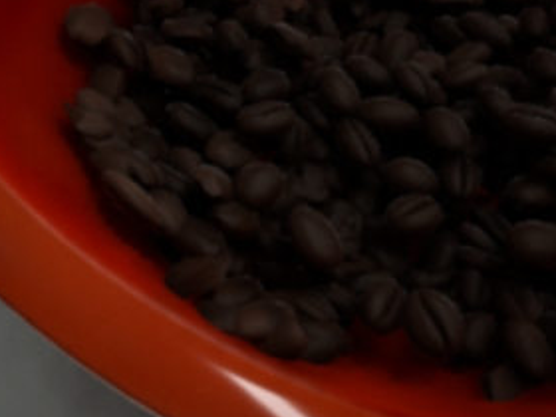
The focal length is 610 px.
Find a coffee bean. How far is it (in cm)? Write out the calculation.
Pixel: (485, 32)
Endpoints: (458, 18), (511, 47)
Size in the image = √((511 − 458)² + (47 − 18)²) = 60 px
Actual size ≈ 1.2 cm
Depth = focal length × actual size ÷ size in the image = 610 × 1.2 ÷ 60 = 12.2 cm
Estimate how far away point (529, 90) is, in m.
0.123
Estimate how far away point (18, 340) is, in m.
0.104
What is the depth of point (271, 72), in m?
0.115
